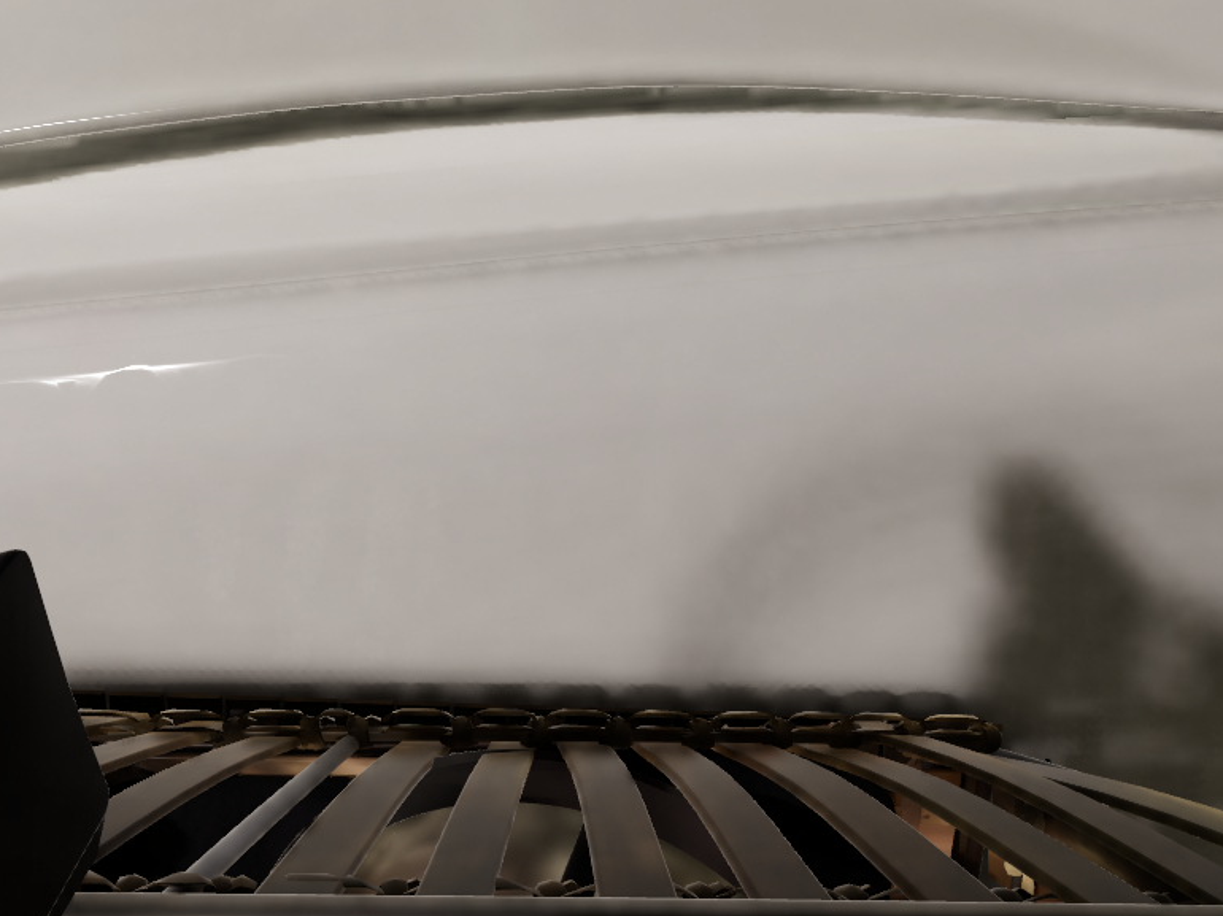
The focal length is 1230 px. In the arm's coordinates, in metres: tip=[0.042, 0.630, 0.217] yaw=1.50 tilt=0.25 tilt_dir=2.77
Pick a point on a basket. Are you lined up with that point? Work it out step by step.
Basket: pixel (1142, 902)
Going straight down, the gripper lands at: (735, 143)
Offset right in the image ≈ 0.040 m
Offset up in the image ≈ -0.064 m
Image right, in the arm's axes = (cos(yaw), sin(yaw)) = (cos(1.50), sin(1.50)) = (0.071, 0.997)
Image up, in the arm's axes = (-sin(yaw), cos(yaw)) = (-0.997, 0.071)
Move = offset right × image right + offset up × image up = 0.040 × (0.071, 0.997) + (-0.064) × (-0.997, 0.071) = (0.067, 0.035) m
Target = tip + move = (0.042, 0.630) + (0.067, 0.035) = (0.109, 0.665) m
Length of the move = √(0.067² + 0.035²) = 0.076 m
Lined up (within 0.02 m)? 0.076 ≥ 0.02, so no
